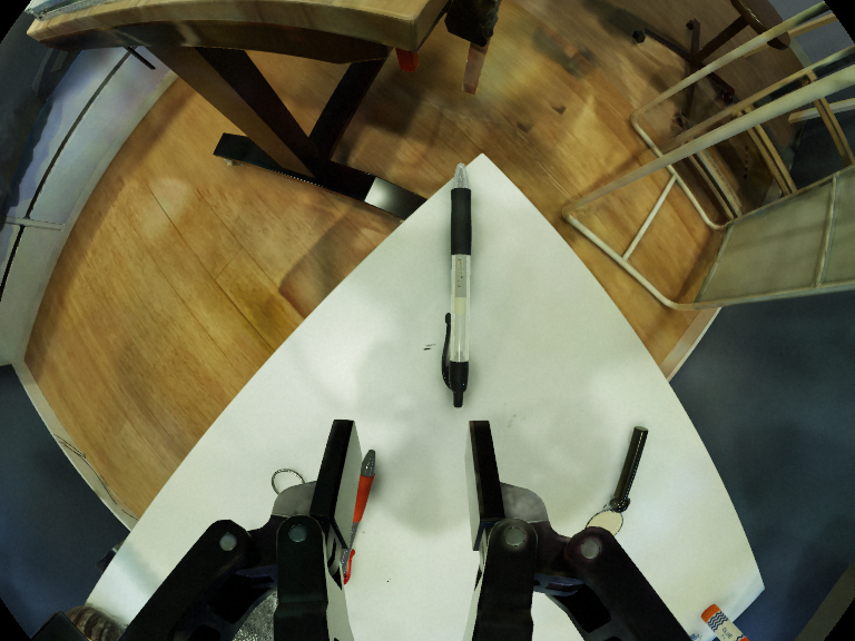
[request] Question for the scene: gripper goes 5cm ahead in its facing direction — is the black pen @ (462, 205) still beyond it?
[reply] yes
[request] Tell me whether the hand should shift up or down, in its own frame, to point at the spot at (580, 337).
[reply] For pointing at the spot at (580, 337), the required vertical shift in the end effector's frame is down.
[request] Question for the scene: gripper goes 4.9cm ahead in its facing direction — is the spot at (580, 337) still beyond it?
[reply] yes
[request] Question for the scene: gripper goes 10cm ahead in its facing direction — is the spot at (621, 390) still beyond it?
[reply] no
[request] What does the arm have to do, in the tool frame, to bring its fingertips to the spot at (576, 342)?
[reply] The gripper should go 10cm right, 2cm down and 9cm forward.
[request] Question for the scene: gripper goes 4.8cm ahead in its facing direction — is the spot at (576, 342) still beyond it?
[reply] yes
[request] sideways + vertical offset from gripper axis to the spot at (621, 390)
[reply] To center the spot at (621, 390) on the tool axis, the gripper moves 14cm right and 5cm down.
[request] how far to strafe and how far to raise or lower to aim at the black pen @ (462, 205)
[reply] Slide 2cm right and 6cm up.
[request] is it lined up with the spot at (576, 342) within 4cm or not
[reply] no
